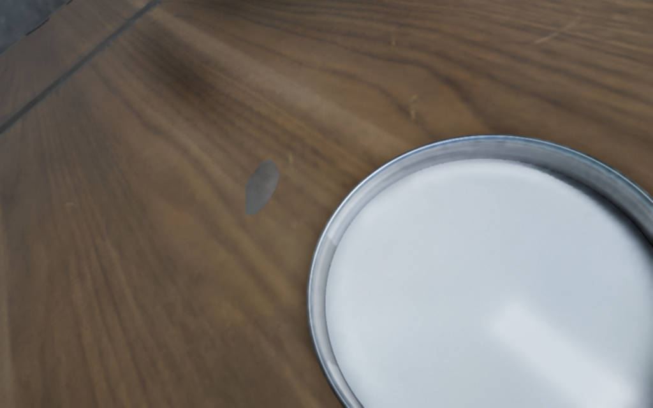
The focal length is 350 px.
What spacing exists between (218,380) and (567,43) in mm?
165

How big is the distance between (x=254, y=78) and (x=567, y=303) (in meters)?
0.170

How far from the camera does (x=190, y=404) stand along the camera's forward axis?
0.107 metres

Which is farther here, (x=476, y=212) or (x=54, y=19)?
(x=54, y=19)

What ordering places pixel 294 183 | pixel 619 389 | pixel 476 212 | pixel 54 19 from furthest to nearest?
pixel 54 19
pixel 294 183
pixel 476 212
pixel 619 389

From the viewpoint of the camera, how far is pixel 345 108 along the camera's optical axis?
5.84 inches

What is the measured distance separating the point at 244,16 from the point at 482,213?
207 mm

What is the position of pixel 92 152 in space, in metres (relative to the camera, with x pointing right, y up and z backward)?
(-0.145, 0.032, -0.213)

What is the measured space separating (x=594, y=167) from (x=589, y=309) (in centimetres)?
3.5

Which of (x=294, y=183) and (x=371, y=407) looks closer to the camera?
(x=371, y=407)

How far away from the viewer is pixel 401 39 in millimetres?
158

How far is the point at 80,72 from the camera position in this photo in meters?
0.291

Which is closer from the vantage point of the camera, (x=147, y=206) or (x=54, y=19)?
(x=147, y=206)

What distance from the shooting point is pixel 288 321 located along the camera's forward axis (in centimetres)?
10.9

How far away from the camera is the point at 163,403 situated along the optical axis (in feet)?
0.362

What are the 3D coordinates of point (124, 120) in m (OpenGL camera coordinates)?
(-0.128, 0.053, -0.219)

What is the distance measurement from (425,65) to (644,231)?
95mm

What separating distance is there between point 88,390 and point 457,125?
162mm

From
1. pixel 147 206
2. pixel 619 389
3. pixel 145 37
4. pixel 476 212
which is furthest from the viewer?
pixel 145 37

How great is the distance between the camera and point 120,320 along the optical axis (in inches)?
5.31

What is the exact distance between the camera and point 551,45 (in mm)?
125

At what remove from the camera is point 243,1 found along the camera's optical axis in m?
0.242

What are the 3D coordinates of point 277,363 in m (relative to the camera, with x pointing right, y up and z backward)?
(-0.015, -0.048, -0.103)
